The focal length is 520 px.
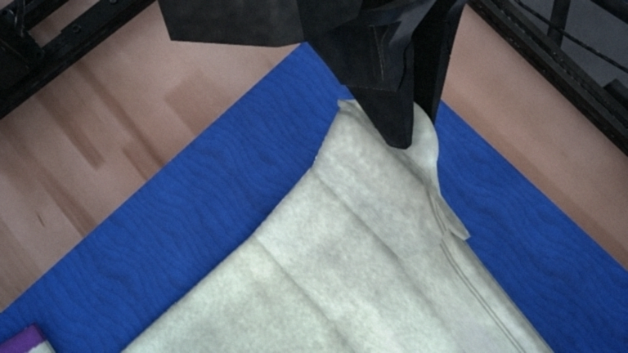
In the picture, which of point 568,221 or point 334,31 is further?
point 568,221

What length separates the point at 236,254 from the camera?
0.360 m

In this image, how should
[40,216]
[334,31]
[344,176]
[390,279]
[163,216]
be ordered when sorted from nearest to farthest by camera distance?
[334,31]
[344,176]
[390,279]
[163,216]
[40,216]

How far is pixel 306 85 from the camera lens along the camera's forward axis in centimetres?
39.3

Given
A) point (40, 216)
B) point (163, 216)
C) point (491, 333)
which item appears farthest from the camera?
point (40, 216)

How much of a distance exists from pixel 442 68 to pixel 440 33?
0.054ft

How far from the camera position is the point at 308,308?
0.352 metres

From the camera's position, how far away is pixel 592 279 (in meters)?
0.360

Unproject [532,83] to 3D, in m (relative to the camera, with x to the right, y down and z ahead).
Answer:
(0.200, -0.085, 0.479)

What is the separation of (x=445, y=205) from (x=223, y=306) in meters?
0.185

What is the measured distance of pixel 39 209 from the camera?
1.510ft

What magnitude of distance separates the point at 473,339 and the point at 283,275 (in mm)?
133

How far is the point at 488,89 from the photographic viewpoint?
0.478 meters

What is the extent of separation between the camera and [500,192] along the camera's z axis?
374 mm

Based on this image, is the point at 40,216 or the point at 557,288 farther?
the point at 40,216

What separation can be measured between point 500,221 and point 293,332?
0.537 feet

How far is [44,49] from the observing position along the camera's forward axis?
470 millimetres

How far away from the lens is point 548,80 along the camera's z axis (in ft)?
1.564

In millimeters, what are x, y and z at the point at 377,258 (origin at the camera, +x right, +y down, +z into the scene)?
(38, 49, 311)

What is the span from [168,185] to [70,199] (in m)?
0.139

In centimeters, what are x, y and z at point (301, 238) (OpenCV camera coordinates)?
(-0.8, 4.0, 33.8)

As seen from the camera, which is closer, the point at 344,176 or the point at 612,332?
the point at 344,176

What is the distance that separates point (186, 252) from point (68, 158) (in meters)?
0.181
